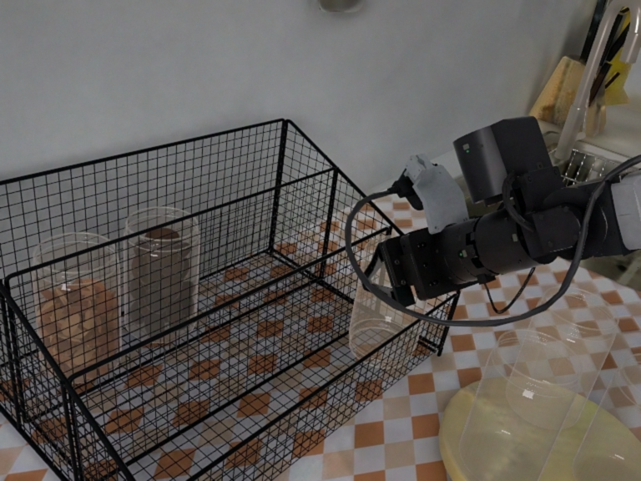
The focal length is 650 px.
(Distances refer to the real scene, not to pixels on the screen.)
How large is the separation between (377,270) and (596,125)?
122.7 centimetres

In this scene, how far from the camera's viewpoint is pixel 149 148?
694mm

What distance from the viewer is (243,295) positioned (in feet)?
1.996

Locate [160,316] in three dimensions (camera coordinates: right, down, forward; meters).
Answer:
(-0.166, 0.079, 0.677)

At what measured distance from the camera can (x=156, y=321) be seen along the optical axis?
67.5 centimetres

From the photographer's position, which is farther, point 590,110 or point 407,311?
point 590,110

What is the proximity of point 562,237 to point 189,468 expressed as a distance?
1.234 feet

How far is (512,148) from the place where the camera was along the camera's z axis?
54.0cm

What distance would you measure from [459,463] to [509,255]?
215mm

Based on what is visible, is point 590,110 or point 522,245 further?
point 590,110

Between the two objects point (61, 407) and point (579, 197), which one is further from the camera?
point (61, 407)

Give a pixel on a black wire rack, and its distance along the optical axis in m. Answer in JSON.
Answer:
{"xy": [92, 422], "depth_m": 0.472}

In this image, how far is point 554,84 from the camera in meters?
1.699

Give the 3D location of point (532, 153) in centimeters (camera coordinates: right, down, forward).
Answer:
(17.6, -7.2, 54.2)

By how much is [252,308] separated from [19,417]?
0.961 ft

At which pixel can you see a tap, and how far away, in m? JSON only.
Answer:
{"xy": [562, 149], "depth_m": 1.492}

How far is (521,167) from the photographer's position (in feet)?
1.764

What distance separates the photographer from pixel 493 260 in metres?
0.571

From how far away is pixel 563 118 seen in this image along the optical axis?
1711 mm
